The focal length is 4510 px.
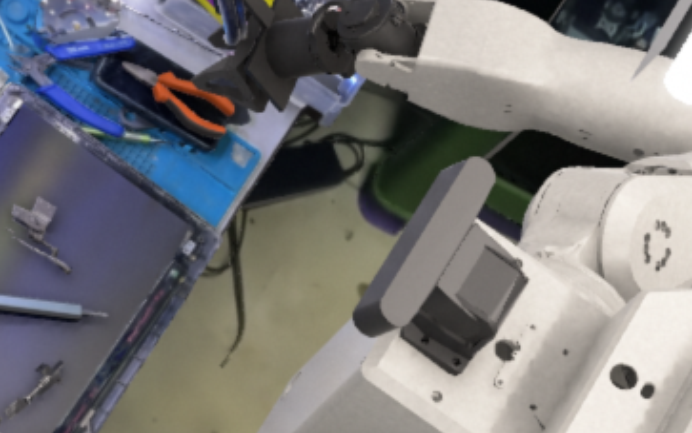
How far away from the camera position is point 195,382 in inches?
208.01

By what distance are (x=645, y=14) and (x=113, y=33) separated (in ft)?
2.520

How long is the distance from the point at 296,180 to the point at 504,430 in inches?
68.48

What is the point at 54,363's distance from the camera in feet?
14.330

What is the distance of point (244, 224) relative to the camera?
5384 mm

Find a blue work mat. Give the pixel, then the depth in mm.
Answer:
(195, 180), 4507 mm

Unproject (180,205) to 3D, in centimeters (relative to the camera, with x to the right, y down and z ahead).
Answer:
(-16.5, -1.1, 448.4)

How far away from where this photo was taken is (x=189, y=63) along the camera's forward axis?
179.42 inches

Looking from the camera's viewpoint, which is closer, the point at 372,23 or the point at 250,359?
the point at 372,23

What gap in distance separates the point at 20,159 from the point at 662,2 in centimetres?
92.7

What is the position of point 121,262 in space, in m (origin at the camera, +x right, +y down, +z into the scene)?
(-0.221, 0.045, 4.433)

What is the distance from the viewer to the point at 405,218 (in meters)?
5.430

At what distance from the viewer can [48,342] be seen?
4.374 meters

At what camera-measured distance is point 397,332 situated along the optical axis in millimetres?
3695

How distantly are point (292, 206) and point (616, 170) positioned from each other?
56.46 inches

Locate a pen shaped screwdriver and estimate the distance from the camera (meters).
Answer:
(35,306), 4.366 meters

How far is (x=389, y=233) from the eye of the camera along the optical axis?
5.448 meters

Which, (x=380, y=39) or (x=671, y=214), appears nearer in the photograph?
(x=671, y=214)

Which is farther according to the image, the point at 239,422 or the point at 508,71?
the point at 239,422

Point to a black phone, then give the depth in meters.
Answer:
[107, 82], 4.483 meters
